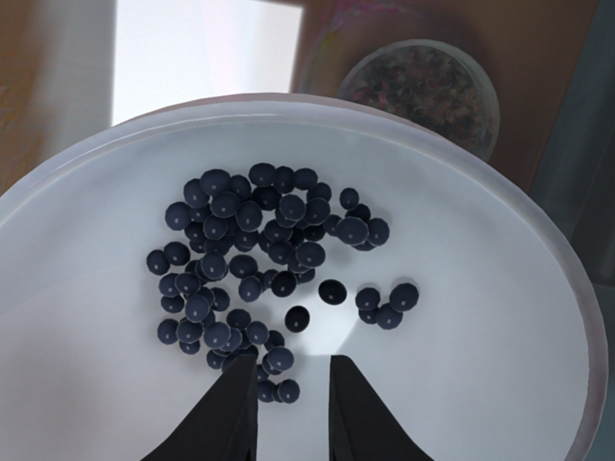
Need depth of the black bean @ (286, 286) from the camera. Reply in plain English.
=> Maybe 15.6 cm.
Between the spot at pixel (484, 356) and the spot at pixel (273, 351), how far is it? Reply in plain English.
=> That's roughly 5.0 cm.
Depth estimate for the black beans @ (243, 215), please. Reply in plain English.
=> Its depth is about 14.7 cm.
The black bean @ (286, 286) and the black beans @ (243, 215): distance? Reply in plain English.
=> Best guess: 2.0 cm.
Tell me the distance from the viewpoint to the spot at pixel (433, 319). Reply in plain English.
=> About 16.5 cm.
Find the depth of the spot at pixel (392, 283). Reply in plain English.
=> Maybe 16.7 cm.
